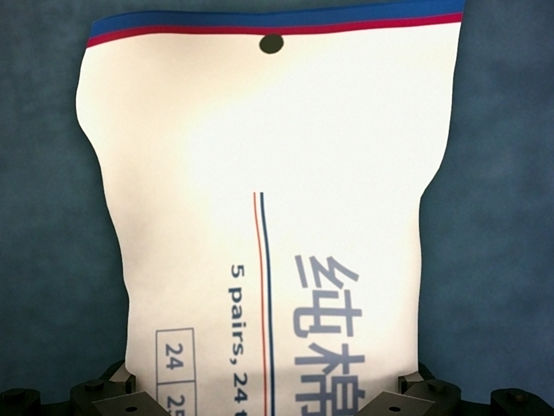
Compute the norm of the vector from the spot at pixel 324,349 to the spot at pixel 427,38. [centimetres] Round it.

10

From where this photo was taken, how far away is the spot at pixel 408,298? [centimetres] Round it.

15

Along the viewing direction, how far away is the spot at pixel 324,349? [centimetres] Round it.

15

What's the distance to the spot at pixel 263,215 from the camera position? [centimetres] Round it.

15

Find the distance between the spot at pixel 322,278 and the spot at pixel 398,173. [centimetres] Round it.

4

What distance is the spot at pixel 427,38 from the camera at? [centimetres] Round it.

16

